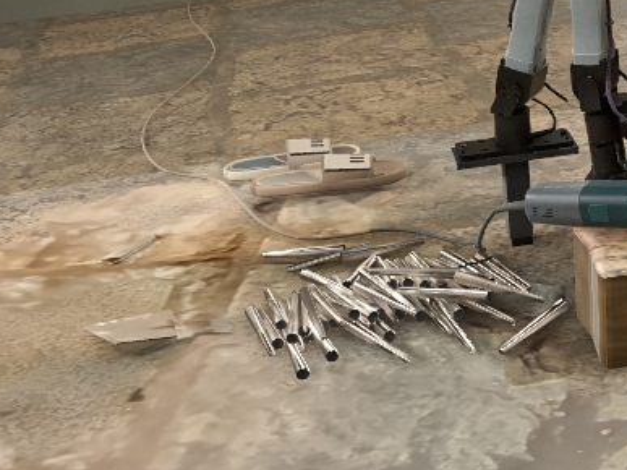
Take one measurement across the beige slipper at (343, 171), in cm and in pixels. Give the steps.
Real size ≈ 33.9 cm
Edges: (251, 180), (406, 165)
Size in the image = √((406 - 251)² + (180 - 165)²) = 156 px
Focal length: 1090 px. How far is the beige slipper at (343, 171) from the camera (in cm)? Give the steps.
Depth = focal length × real size / size in the image = 1090 × 33.9 / 156 = 236.9 cm
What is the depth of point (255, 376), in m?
1.637
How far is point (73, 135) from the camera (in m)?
2.895
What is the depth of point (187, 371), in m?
1.675
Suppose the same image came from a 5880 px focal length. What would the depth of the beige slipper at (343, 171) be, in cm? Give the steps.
Depth = focal length × real size / size in the image = 5880 × 33.9 / 156 = 1277.8 cm
